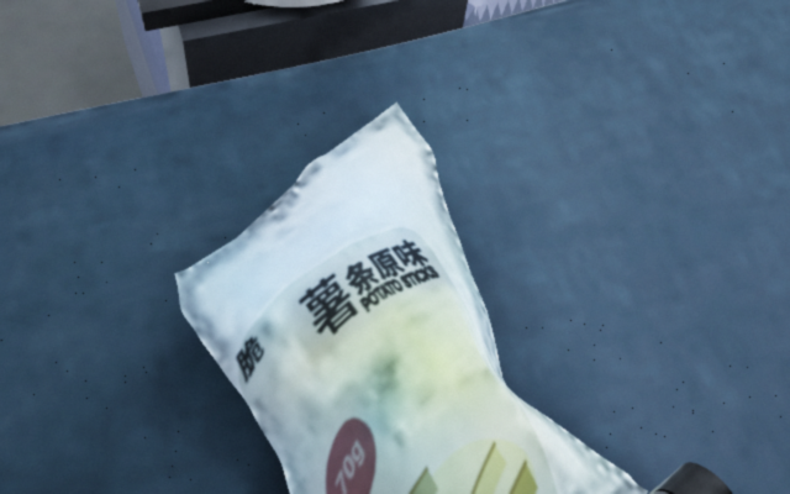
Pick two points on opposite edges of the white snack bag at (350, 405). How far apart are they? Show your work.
Actual span ≈ 9.0 cm
Edges: (276, 453), (488, 318)
Apparent span = √((488 - 276)² + (453 - 318)²) = 251 px
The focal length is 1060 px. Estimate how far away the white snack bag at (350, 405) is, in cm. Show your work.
Depth = focal length · actual span / apparent span = 1060 · 9.0 / 251 = 38.0 cm
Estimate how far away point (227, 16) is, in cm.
49.0
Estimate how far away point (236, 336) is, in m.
0.362
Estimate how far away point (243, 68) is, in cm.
51.1
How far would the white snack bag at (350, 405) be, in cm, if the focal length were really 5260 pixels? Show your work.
Depth = focal length · actual span / apparent span = 5260 · 9.0 / 251 = 188.6 cm
